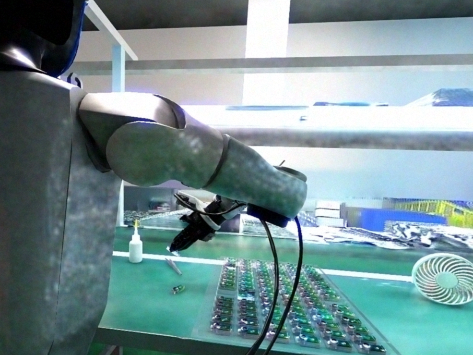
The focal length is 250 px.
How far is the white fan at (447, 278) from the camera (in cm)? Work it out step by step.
True span ≈ 10.7 cm
Opposite edges: (436, 302), (459, 256)
Span in pixels = √((459 − 436)² + (302 − 256)²) = 51 px
Depth = focal length × true span ÷ span in pixels = 250 × 10.7 ÷ 51 = 52.5 cm
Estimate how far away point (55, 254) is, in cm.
18.7
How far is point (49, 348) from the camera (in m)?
0.19
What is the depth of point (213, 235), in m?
0.52
